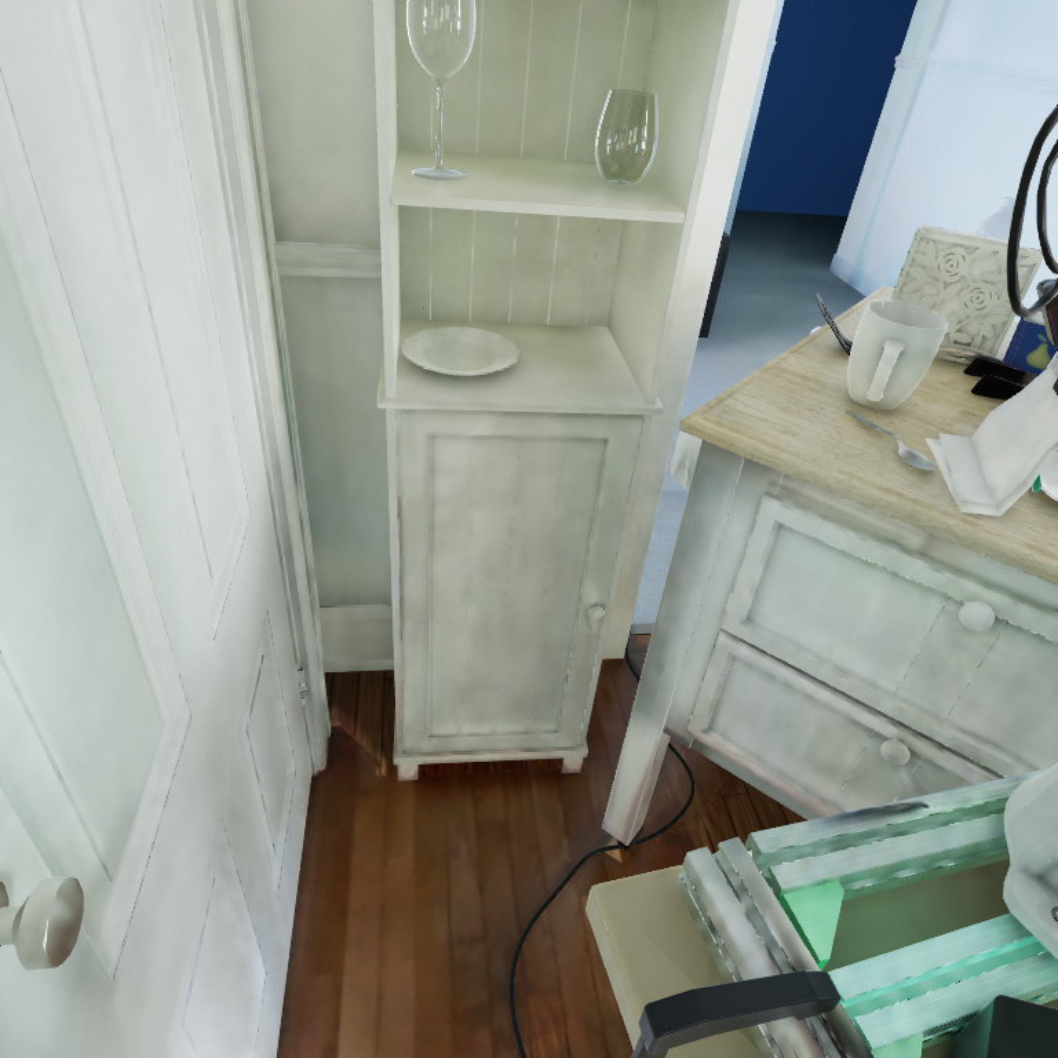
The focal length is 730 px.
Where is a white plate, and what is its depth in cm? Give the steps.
Position in the image: (458, 342)
Endpoints: (402, 351), (519, 351)
Size in the image = 519 - 402 = 117 px
Actual size ~ 17.2 cm
Depth = focal length * actual size / size in the image = 730 * 17.2 / 117 = 107.3 cm
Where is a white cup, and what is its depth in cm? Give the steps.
Position in the image: (896, 361)
Endpoints: (872, 407), (911, 304)
Size in the image = sqrt((911 - 872)**2 + (407 - 304)**2) = 110 px
Actual size ~ 13.4 cm
Depth = focal length * actual size / size in the image = 730 * 13.4 / 110 = 88.9 cm
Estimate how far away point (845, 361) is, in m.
1.028
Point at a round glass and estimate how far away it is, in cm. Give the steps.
Position in the image: (627, 164)
Endpoints: (626, 89), (626, 185)
Size in the image = 185 - 89 = 96 px
Actual size ~ 12.0 cm
Depth = focal length * actual size / size in the image = 730 * 12.0 / 96 = 91.2 cm
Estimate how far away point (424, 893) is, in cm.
128.6
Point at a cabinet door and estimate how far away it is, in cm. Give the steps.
Position in the image: (517, 664)
Endpoints: (401, 581), (610, 581)
Size in the image = 610 - 401 = 209 px
Actual size ~ 34.1 cm
Depth = focal length * actual size / size in the image = 730 * 34.1 / 209 = 119.1 cm
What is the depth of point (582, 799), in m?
1.461
